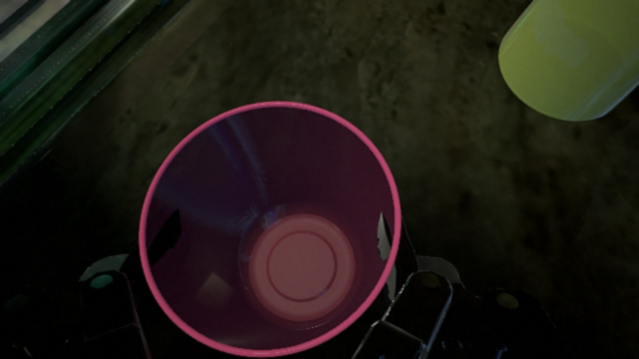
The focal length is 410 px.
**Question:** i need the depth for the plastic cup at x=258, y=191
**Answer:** 0.181 m

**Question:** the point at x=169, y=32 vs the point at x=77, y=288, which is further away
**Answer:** the point at x=169, y=32

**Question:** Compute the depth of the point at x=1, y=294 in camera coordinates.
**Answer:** 0.104 m

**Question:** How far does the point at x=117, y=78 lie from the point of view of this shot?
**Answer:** 0.240 m

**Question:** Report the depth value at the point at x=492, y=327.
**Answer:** 0.100 m

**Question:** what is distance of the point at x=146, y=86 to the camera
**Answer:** 0.238 m

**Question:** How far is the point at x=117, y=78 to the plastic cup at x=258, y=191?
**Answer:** 0.127 m

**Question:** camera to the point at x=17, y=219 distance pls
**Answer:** 0.209 m

